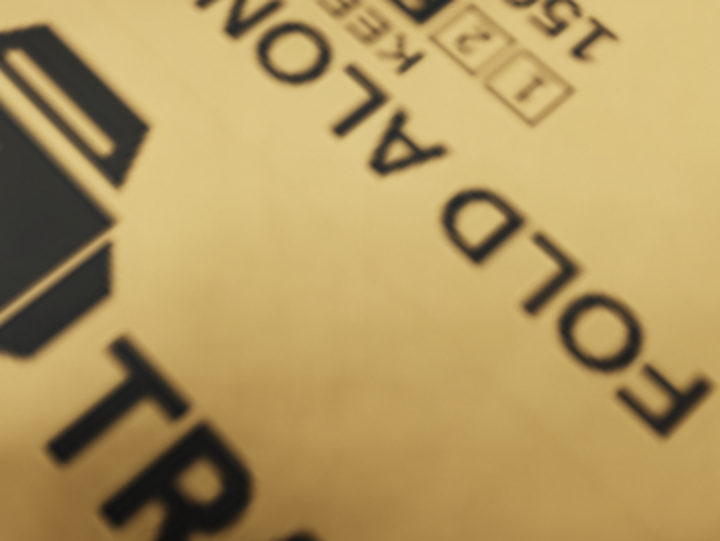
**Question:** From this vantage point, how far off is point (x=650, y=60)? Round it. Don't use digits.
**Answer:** twelve centimetres

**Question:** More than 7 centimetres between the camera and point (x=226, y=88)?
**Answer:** yes

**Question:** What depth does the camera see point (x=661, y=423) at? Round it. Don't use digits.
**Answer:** eleven centimetres

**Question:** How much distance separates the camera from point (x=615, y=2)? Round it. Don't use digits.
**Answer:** thirteen centimetres

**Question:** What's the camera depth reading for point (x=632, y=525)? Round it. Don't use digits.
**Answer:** ten centimetres

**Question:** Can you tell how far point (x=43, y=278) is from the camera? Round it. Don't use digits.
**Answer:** eleven centimetres

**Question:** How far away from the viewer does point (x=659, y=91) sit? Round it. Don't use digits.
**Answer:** twelve centimetres

